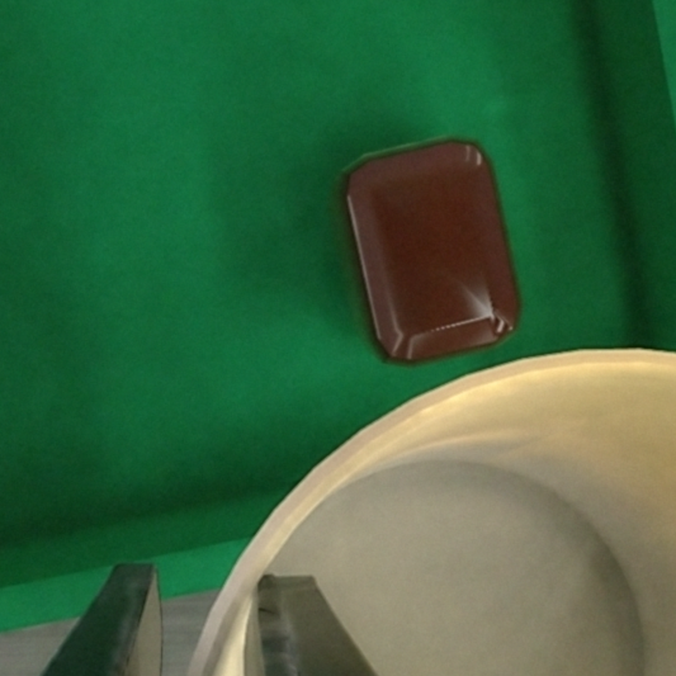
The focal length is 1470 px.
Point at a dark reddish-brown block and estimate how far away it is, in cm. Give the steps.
Position in the image: (450, 278)
Edges: (401, 144), (449, 360)
Size in pixels = sqrt((449 - 401)^2 + (360 - 144)^2) = 221 px
True size ≈ 5.1 cm
Distance = focal length * true size / size in pixels = 1470 * 5.1 / 221 = 33.9 cm
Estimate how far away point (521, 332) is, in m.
0.41
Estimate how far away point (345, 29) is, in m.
0.41
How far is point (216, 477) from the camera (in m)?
0.42
